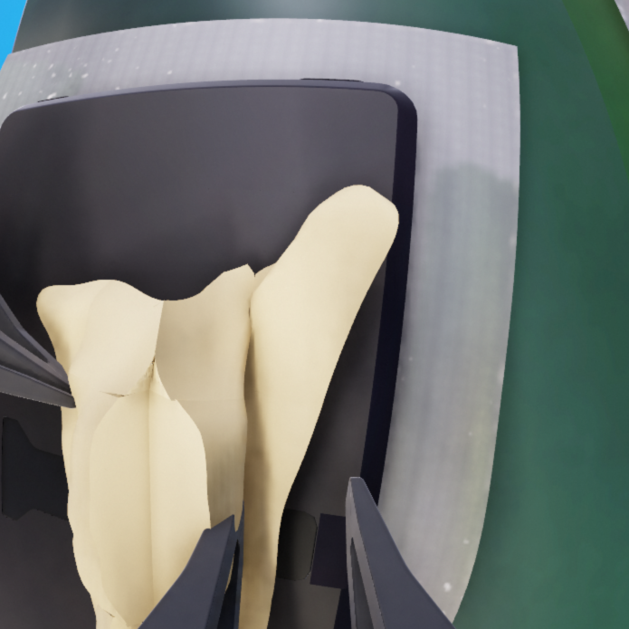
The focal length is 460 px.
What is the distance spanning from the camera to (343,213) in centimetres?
11.8

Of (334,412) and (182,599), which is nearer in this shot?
(182,599)

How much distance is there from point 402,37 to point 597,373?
160 mm

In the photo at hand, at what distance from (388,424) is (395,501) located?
1.27 inches

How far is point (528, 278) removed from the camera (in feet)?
0.53

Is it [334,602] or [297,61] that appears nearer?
[334,602]

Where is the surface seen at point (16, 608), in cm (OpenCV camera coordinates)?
(-13.6, 13.3, 14.9)

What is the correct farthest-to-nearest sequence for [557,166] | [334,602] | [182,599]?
[557,166], [334,602], [182,599]

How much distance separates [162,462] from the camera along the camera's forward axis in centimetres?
9.7

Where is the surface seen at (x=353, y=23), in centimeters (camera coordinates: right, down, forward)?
(1.8, -13.0, 17.7)

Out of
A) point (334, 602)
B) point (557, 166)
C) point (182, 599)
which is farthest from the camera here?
point (557, 166)

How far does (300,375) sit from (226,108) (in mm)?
105

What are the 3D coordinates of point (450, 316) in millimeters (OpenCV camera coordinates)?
(48, 0, 160)

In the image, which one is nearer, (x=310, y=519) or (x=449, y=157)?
(x=310, y=519)

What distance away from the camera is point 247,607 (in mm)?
120

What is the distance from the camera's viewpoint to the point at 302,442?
4.98 inches

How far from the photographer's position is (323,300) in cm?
12.3

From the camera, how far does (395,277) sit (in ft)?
0.49

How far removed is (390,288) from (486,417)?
5.9cm

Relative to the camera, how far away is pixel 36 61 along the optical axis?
198 millimetres

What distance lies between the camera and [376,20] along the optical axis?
0.18 meters

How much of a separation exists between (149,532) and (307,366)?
0.199 feet

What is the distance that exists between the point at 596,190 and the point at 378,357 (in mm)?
118
